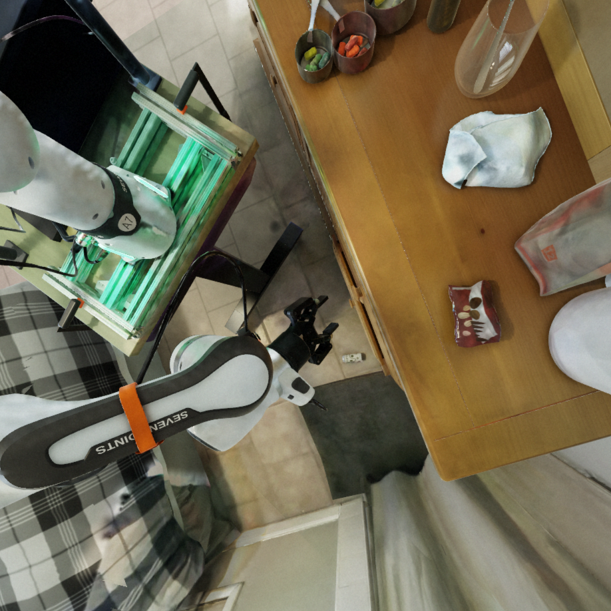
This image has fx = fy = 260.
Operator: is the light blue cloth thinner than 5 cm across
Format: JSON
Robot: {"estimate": false}
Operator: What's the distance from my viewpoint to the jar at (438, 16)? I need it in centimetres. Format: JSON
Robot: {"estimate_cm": 41.1}
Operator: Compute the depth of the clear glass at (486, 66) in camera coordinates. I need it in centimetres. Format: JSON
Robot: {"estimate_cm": 36.5}
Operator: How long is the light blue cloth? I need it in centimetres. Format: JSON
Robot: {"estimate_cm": 16.2}
